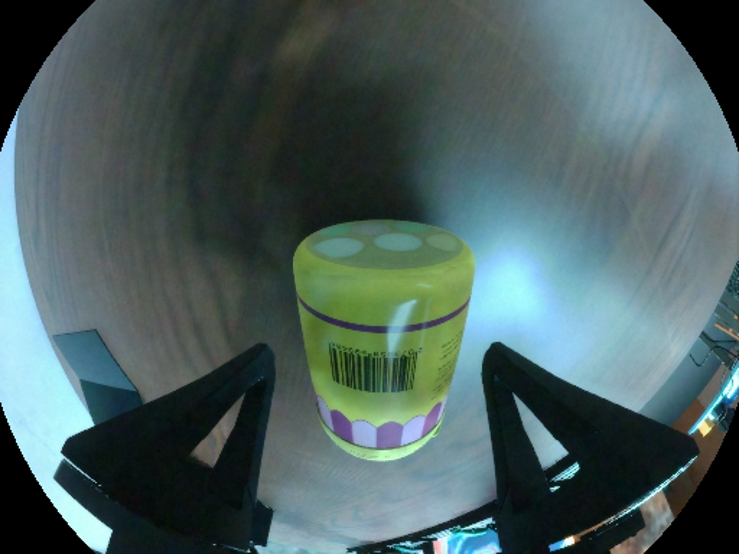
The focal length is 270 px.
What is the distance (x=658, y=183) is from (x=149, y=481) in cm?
24.5

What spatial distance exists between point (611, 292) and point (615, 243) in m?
0.03

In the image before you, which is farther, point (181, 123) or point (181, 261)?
point (181, 261)

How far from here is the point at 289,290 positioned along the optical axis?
126 millimetres

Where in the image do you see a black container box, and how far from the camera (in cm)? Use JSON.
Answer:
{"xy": [114, 400], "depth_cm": 19.3}

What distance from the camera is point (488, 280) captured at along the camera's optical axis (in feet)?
0.39

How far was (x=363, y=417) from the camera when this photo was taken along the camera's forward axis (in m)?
0.08

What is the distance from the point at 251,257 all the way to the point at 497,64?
0.14 m

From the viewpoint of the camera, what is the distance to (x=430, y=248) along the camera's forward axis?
0.238ft

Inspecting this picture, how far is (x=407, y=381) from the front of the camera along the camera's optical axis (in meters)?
0.07

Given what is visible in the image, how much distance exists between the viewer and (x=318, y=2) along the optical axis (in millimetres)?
67

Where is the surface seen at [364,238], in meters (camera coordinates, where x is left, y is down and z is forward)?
(0.002, -0.012, 0.081)

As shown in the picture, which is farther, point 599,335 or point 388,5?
point 599,335

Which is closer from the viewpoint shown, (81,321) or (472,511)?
(81,321)

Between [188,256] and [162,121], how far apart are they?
7.2 cm

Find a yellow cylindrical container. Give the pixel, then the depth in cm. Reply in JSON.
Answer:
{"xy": [363, 344], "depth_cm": 6.5}

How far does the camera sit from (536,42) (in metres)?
0.07

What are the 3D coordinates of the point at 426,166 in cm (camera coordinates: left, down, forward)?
(-2.3, -4.4, 9.9)

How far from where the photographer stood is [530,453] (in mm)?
65
